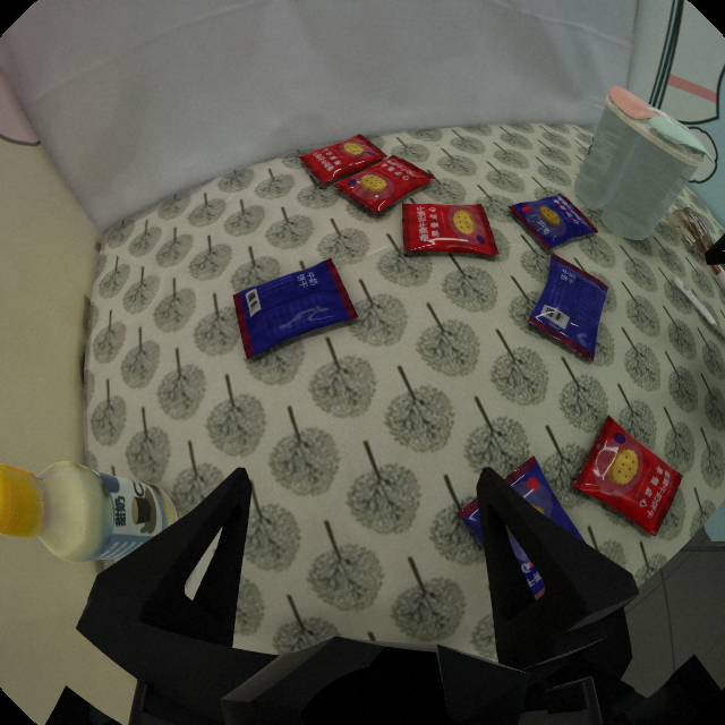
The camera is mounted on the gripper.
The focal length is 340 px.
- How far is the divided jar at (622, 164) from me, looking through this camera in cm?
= 24.8
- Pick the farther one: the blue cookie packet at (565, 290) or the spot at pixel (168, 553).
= blue cookie packet at (565, 290)
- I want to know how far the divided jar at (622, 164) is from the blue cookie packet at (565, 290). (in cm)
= 18.8
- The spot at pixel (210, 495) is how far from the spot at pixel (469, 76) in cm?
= 54.7
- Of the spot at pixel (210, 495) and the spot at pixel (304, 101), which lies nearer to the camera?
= spot at pixel (210, 495)
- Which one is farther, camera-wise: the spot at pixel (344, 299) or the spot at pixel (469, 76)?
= spot at pixel (469, 76)
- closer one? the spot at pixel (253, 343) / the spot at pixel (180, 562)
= spot at pixel (180, 562)
